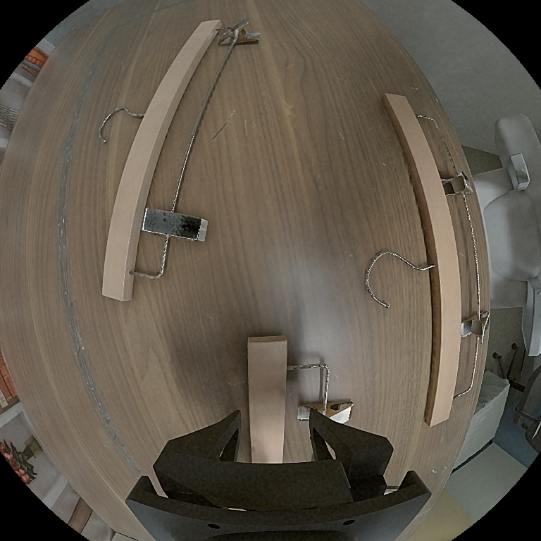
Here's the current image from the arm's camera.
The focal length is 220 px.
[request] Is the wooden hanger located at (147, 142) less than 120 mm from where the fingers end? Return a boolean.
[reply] false
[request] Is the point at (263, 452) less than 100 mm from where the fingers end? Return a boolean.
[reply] true
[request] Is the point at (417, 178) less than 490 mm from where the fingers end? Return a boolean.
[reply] true
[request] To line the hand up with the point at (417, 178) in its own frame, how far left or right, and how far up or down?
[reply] right by 129 mm and up by 186 mm
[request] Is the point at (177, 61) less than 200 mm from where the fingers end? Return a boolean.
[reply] false
